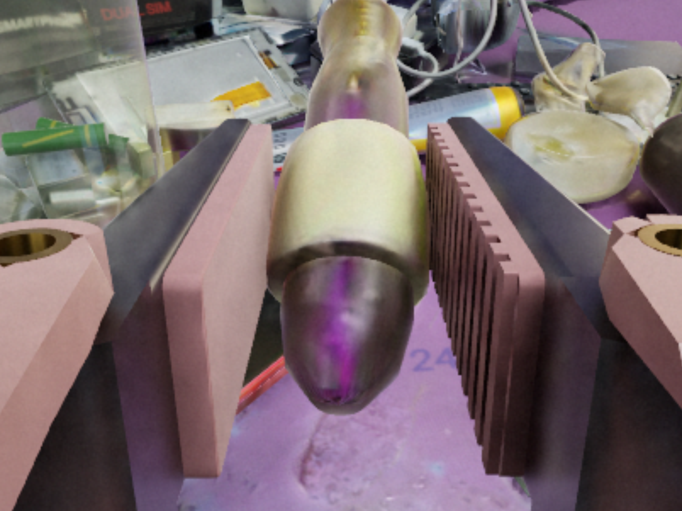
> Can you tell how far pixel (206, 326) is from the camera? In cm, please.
5.5 centimeters
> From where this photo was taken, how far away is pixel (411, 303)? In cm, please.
9.4 centimeters
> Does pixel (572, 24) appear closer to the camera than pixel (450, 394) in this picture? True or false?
False
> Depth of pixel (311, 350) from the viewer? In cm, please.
8.7 centimeters
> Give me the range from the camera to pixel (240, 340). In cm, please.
7.3 centimeters
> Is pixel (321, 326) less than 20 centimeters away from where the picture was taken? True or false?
True
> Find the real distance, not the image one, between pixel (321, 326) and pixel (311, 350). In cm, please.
0.3 centimeters
